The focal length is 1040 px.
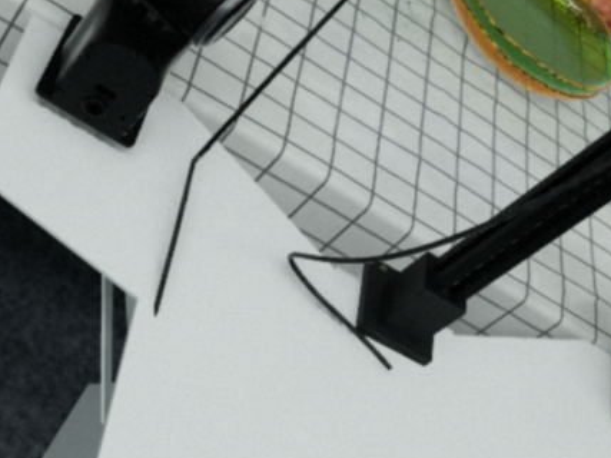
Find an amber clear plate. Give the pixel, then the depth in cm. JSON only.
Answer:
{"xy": [525, 79], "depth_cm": 113.5}

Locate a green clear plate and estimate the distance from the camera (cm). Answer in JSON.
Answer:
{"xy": [521, 27], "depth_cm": 122.3}

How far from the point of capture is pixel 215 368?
736 millimetres

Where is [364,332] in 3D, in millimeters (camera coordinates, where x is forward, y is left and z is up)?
(835, -47, -84)

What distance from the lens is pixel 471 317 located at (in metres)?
1.02

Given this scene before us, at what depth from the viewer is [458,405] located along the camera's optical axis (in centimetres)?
86.0

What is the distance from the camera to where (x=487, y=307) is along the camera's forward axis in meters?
1.00

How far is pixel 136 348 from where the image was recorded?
0.71m

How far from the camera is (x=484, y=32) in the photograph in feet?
3.67

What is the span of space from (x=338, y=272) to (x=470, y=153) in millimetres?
266

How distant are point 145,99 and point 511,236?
0.28 m

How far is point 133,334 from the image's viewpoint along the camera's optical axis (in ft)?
2.33

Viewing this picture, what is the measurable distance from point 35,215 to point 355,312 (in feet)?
0.89

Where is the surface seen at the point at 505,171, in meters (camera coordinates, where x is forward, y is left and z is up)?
(1.079, -0.209, 0.060)

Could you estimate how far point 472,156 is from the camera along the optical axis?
3.462 ft
